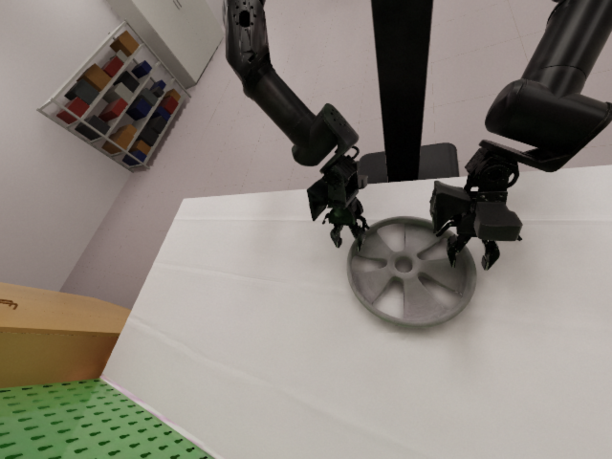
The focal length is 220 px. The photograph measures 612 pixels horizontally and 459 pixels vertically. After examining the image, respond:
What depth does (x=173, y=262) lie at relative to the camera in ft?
3.168

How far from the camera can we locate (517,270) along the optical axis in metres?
0.542

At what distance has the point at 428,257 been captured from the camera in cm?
61.5

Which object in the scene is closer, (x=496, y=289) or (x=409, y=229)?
(x=496, y=289)

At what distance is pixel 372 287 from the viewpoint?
2.001 ft

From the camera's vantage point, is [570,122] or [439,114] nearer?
[570,122]

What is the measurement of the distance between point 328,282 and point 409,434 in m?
0.365

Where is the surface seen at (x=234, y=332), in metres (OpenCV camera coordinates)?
(-0.247, 0.344, 0.708)

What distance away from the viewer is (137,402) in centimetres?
71.3

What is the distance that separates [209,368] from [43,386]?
59.0 centimetres

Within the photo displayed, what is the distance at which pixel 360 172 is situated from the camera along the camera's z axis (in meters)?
1.551

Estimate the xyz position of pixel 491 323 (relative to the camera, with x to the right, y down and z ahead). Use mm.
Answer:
(396, 206, 514)

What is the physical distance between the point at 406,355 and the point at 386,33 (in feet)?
3.047

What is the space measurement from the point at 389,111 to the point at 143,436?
138.6cm

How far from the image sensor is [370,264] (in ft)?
2.159

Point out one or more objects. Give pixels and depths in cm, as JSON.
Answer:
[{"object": "gray spoked wheel", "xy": [415, 312], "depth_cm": 55.4}]

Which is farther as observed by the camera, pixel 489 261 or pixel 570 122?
pixel 489 261

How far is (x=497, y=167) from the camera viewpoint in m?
0.383
